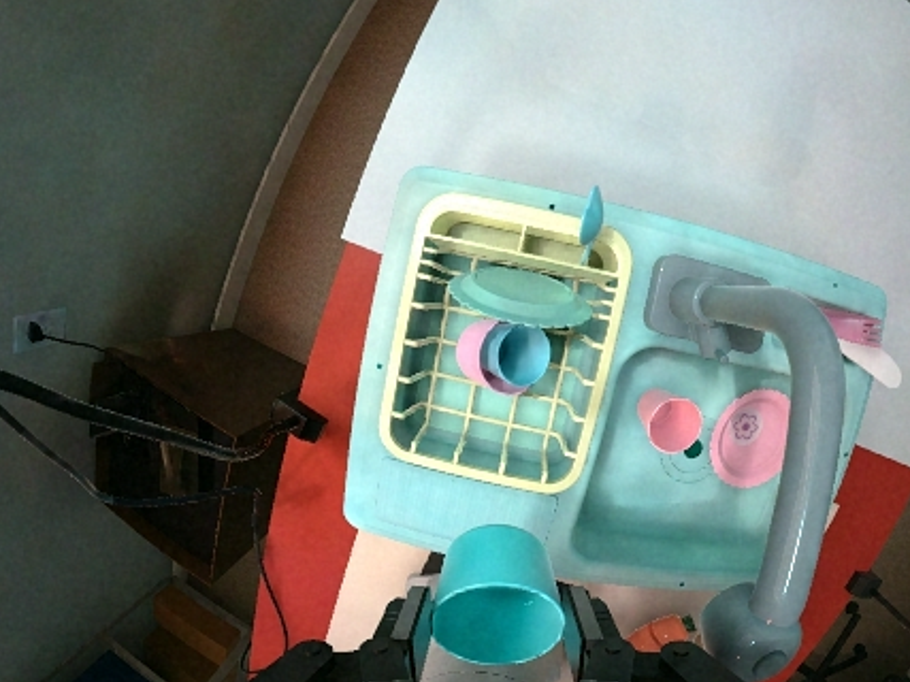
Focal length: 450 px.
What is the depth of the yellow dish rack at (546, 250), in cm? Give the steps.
True size ~ 18.2 cm
Edges: (474, 479), (533, 206)
Size in pixels = sqrt((533 - 474)**2 + (479 - 206)**2) = 279 px
Distance from the camera = focal length * true size / size in pixels = 450 * 18.2 / 279 = 29.4 cm
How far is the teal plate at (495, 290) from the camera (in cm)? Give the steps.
True size ~ 8.9 cm
Edges: (449, 283), (592, 311)
Size in pixels = sqrt((592 - 449)**2 + (311 - 283)**2) = 146 px
Distance from the camera = focal length * true size / size in pixels = 450 * 8.9 / 146 = 27.4 cm
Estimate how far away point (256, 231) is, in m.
1.136
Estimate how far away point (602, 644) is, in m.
0.100
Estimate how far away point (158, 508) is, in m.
0.771
